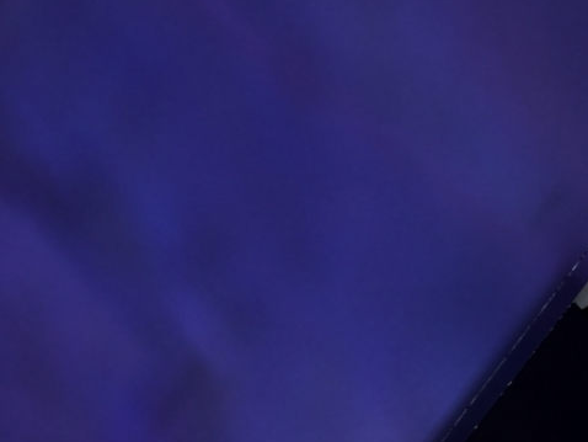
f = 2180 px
Where along the depth axis is the spot at pixel x=119, y=22, counting from the camera?

287 centimeters

I want to know how far the spot at pixel x=503, y=100 is from the camera.

249 centimeters

Estimate depth: the spot at pixel x=538, y=148.

248 centimeters

